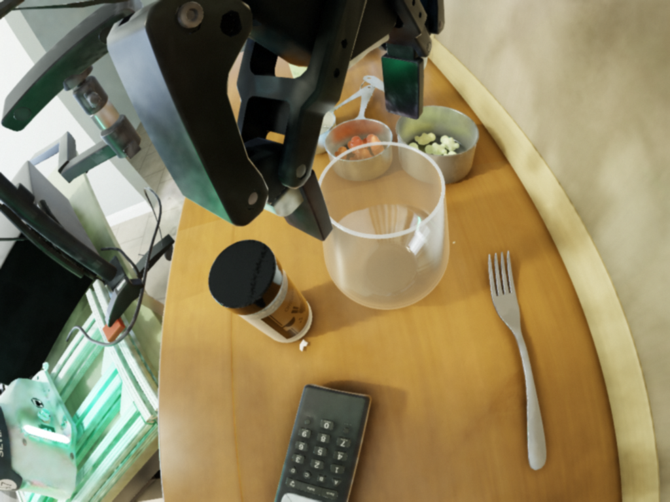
Measured from the camera, the spot at pixel [513, 116] is 25.5 cm away.
Of the black remote at [320, 441] and the silver utensil at [501, 304], the camera is closer to the black remote.
The glass cup at [384, 264] is at a depth of 16.0 cm.
From the camera's viewpoint, the farther of the spot at pixel [35, 414] and the spot at pixel [280, 497] is the spot at pixel [35, 414].
Measured from the camera, the farther of the spot at pixel [172, 219] and the spot at pixel [598, 175] is the spot at pixel [172, 219].
For the spot at pixel [534, 117] versus the spot at pixel [467, 436], closer to the camera is the spot at pixel [467, 436].
As the crow flies, the glass cup at [384, 264] to the silver utensil at [501, 304] is 12.5 cm.
